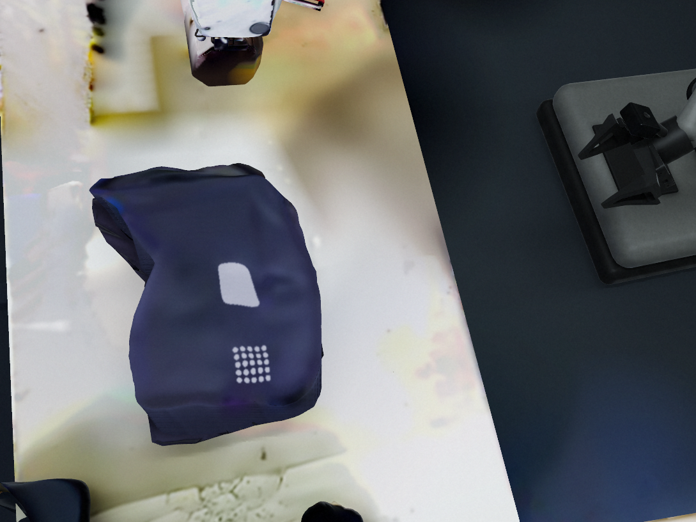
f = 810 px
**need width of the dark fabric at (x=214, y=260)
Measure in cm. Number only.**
17.7

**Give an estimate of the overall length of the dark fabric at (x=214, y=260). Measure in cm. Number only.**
25.7

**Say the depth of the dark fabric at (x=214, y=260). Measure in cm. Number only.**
78.4

